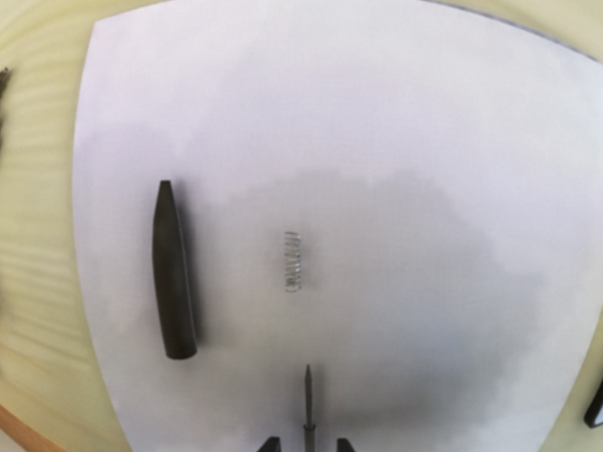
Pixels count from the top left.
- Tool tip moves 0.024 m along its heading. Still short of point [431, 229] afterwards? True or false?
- False
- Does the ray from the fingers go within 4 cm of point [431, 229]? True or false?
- False
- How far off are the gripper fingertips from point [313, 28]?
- Approximately 5.1 in
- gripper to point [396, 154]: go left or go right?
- Right
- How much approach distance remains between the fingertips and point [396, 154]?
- Approximately 0.5 in
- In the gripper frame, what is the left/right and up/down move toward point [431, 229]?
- 1.4 in right and 2.7 in up
